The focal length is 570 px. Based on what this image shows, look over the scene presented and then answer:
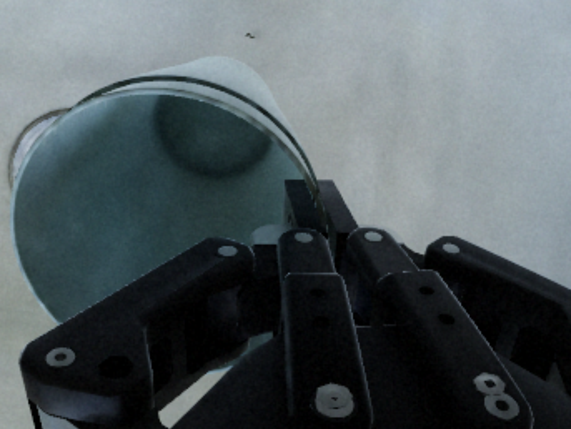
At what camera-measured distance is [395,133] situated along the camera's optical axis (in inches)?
14.14

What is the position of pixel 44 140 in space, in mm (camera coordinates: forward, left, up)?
(135, 61, 19)

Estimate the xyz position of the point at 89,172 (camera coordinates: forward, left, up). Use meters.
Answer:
(0.191, 0.069, 0.015)

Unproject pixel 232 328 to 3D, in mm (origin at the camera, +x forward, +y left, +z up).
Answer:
(128, 12, -26)

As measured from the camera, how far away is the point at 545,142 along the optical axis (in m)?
0.220

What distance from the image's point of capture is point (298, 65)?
35.1cm

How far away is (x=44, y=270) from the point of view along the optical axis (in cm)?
16.0

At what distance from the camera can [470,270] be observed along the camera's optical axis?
12.4 centimetres

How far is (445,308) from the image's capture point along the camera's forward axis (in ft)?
0.329

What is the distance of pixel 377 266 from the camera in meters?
0.121

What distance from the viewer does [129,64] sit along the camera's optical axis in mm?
350

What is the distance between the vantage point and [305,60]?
0.350 metres

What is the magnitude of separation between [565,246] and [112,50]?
28.8 cm
